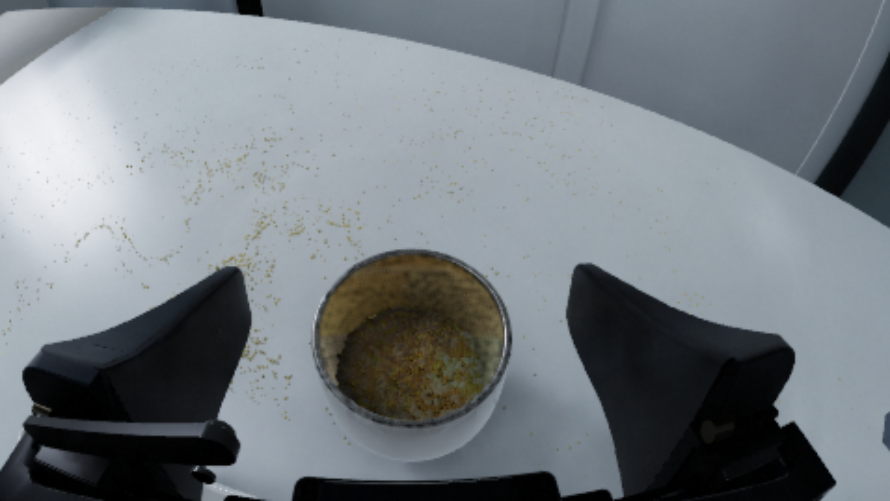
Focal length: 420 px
Required end-effector translation to the metal cup at column 449, row 298, in cm?
1.7 cm to the right; 3.0 cm down; 3.9 cm forward
how much further does the gripper need to advance to be level with the grains at column 403, row 367
Measure in cm.
1.9 cm
lateral/vertical alignment correction for the spot at column 313, row 298
Measure in cm.
5.3 cm to the left; 6.4 cm down
The spot at column 732, row 282 vs the spot at column 539, row 235, closer to tool tip?
The spot at column 539, row 235
How far is the grains at column 403, row 367 displaced vertically from the end effector's aim, in the end effector frame, in cm?
5.0 cm down
How far does the grains at column 403, row 367 sit to either side of the jaws, in cm?
0.2 cm to the left
